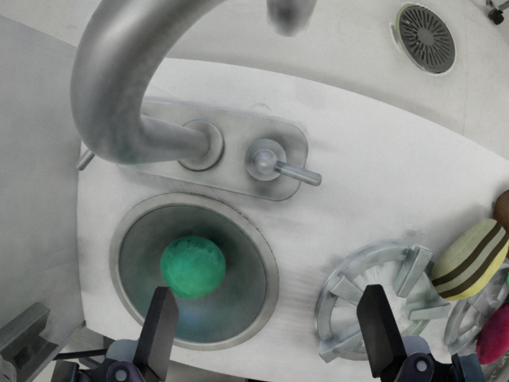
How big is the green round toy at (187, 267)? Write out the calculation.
Physical size ≈ 6.2 cm
Opposite edges: (160, 267), (225, 267)
Size in the image = 225 − 160 = 65 px
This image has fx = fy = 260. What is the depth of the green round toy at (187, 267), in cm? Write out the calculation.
Depth = focal length × physical size / size in the image = 260 × 6.2 / 65 = 24.8 cm
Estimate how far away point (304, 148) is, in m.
0.18
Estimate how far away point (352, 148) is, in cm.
19.4
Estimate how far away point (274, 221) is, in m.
0.21
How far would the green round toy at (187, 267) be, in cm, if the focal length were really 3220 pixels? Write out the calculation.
Depth = focal length × physical size / size in the image = 3220 × 6.2 / 65 = 307.1 cm
